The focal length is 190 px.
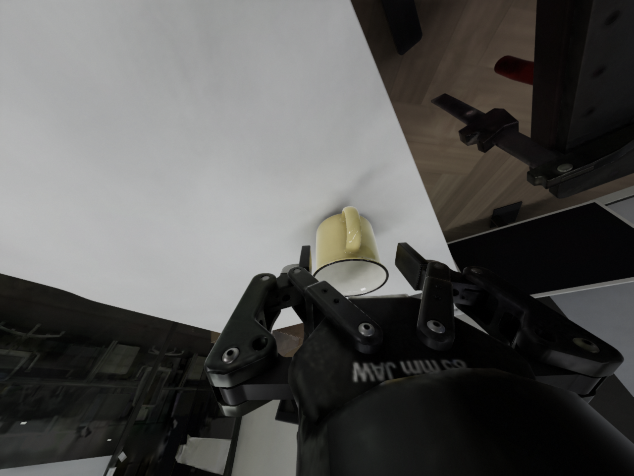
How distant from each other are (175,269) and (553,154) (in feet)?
1.861

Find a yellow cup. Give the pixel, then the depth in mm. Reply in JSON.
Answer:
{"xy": [355, 270], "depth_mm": 295}

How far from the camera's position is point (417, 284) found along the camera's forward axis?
130 mm

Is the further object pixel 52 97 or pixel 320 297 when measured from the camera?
pixel 52 97

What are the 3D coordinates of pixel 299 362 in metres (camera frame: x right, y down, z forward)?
(-0.006, 0.043, 0.067)

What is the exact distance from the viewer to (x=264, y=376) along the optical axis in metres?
0.069

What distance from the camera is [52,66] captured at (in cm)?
15.6

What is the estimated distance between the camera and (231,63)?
0.505 ft

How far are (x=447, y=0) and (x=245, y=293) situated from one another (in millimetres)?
1008

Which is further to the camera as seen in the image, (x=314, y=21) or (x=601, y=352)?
(x=314, y=21)

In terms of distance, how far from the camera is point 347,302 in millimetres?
84

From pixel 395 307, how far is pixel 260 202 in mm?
220

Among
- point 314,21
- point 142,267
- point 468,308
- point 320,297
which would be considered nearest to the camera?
point 320,297

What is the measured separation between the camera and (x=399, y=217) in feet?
0.915

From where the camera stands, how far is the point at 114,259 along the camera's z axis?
363mm

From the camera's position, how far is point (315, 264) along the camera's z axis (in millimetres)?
374

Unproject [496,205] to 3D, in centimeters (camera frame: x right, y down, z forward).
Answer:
(112.5, -20.7, 120.2)

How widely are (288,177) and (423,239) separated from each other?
0.239 m
